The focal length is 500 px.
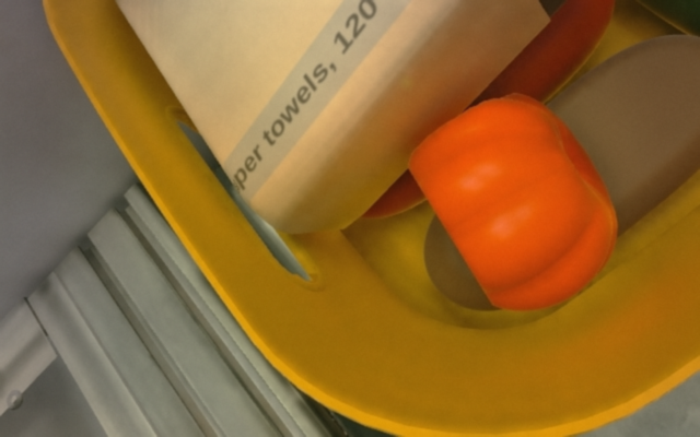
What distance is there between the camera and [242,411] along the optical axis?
22.5 cm

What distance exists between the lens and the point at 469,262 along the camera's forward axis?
12.7cm

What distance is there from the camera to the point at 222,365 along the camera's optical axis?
23.3 centimetres

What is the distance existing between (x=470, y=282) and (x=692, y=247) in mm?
63

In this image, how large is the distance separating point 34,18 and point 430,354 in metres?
0.18

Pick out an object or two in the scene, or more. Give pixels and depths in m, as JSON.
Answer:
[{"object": "red-orange ribbed vegetable", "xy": [491, 165], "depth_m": 0.121}]

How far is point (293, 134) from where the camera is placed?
0.13 meters

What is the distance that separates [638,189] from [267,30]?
0.403 ft

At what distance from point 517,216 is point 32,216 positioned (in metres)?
0.23

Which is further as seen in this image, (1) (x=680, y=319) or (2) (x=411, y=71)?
(2) (x=411, y=71)

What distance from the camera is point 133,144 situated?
0.406 ft

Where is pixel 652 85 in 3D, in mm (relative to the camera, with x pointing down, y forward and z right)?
(-43, 162, 98)

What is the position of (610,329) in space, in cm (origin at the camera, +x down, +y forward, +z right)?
(2.7, 12.0, 6.3)

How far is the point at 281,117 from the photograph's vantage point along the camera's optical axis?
129 millimetres

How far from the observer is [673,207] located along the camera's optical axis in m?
0.18

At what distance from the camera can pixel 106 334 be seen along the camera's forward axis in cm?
25.5

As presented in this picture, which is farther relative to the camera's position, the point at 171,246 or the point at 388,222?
the point at 171,246

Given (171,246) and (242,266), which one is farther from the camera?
(171,246)
